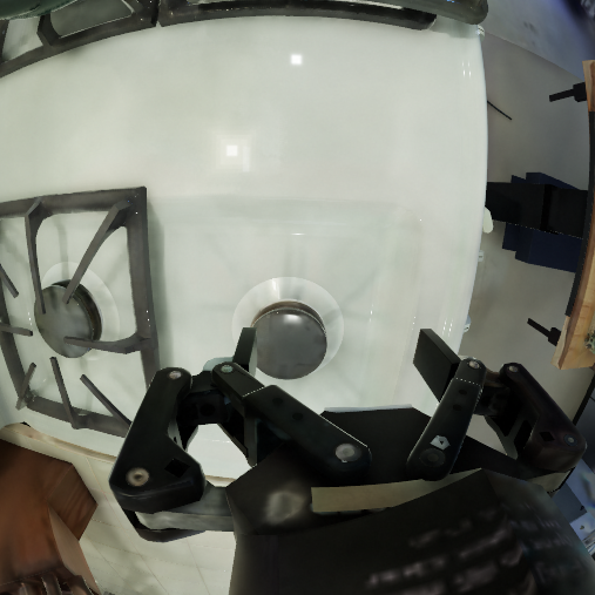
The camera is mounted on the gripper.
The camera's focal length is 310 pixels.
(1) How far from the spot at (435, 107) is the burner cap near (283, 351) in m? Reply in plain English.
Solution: Going straight from the burner cap near (283, 351) to the spot at (435, 107) covers 0.24 m.
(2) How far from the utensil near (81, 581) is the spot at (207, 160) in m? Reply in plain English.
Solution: Going straight from the spot at (207, 160) to the utensil near (81, 581) covers 0.43 m.
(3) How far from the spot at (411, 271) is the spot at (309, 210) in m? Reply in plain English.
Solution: Going straight from the spot at (309, 210) to the spot at (411, 271) covers 0.10 m.
